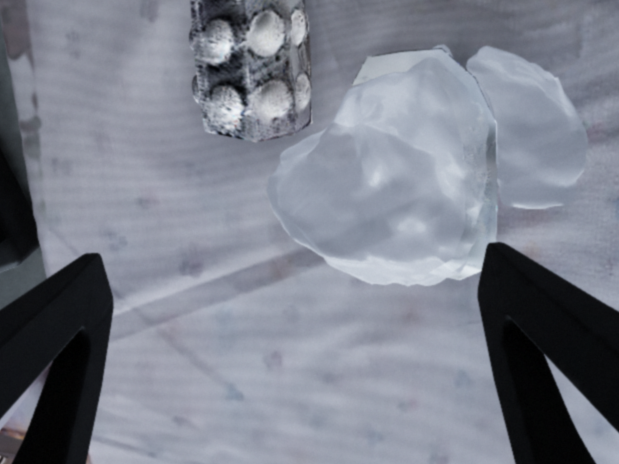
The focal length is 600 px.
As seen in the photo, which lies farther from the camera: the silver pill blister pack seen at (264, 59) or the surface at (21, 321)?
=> the silver pill blister pack seen at (264, 59)
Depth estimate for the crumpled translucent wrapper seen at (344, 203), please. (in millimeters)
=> roughly 190 mm
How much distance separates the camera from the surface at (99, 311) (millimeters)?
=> roughly 113 mm
